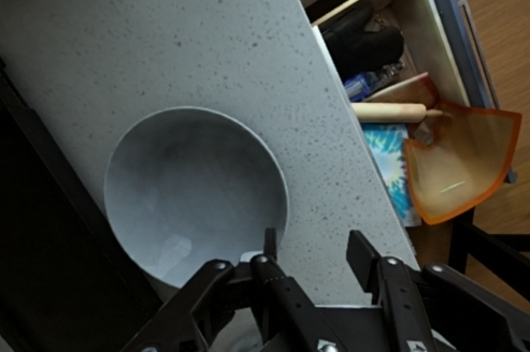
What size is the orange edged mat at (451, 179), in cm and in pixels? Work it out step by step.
Real span ≈ 33.6 cm
Endpoints: (444, 220), (466, 106)
Apparent span = √((466 - 444)² + (220 - 106)²) = 116 px
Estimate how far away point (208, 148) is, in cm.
29.8
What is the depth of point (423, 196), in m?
0.84
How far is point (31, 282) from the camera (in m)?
0.35
